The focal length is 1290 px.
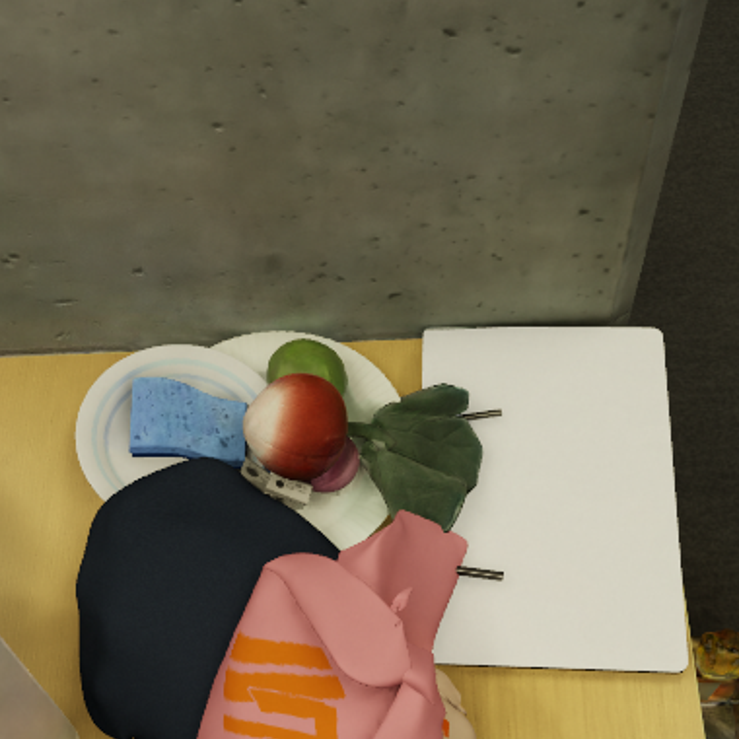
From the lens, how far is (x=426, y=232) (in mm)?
996

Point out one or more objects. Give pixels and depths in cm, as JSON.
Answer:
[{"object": "white flat board", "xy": [559, 426], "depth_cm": 105.7}]

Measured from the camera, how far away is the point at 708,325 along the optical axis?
6.498ft

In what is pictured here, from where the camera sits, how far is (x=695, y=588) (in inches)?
69.26

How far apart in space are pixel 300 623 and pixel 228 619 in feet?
0.25

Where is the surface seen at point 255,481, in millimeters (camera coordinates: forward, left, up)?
(1027, 91, -90)

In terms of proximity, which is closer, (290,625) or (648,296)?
(290,625)

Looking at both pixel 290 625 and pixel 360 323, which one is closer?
pixel 290 625

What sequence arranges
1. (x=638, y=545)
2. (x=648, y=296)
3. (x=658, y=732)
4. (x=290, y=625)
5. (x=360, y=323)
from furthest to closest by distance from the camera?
(x=648, y=296), (x=360, y=323), (x=638, y=545), (x=658, y=732), (x=290, y=625)

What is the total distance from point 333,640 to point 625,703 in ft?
0.85

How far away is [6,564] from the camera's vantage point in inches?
39.98

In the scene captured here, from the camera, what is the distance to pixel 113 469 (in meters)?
1.03

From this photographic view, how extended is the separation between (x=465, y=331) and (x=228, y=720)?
42.2cm

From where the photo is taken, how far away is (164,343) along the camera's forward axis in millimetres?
1117

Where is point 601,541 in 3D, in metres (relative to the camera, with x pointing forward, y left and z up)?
(1.002, -0.180, -0.134)

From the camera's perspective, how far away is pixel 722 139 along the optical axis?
2.17 metres

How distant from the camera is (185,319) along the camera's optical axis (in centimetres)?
108.7

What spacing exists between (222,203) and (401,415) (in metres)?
0.23
